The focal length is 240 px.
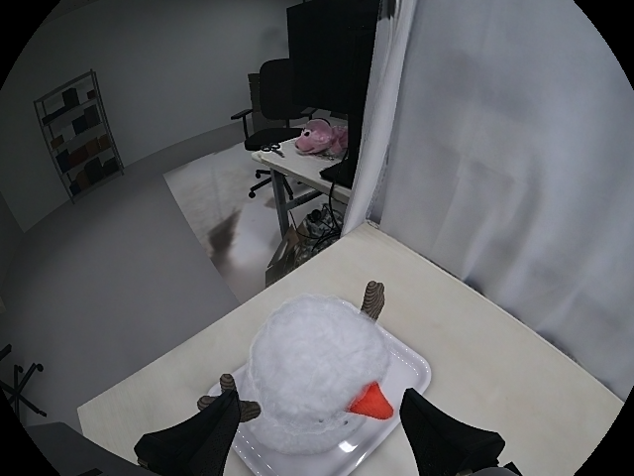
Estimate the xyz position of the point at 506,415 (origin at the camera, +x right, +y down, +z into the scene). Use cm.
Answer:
(27.2, 25.4, 20.0)

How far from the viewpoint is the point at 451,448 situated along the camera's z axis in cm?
5.9

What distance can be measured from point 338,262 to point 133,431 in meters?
0.462

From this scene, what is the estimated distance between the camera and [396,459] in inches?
7.57

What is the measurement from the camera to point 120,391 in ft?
0.778

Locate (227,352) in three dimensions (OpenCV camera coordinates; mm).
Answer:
(-133, 170, 313)

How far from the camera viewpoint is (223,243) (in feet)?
5.211

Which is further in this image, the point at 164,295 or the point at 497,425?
the point at 164,295

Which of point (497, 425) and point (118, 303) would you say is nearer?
point (497, 425)

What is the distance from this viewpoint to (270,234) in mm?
1641

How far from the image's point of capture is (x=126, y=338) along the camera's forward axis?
1.005 m

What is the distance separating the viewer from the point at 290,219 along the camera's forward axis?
1.759 meters

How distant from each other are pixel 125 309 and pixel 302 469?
155.6 cm

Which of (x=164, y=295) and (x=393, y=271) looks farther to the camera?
(x=164, y=295)

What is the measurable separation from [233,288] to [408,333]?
1164 mm

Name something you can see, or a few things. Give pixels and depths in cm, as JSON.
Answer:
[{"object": "plush snowman", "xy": [332, 355], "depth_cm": 13.0}]

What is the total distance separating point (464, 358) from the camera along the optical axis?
11.16 inches

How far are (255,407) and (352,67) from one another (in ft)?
2.053
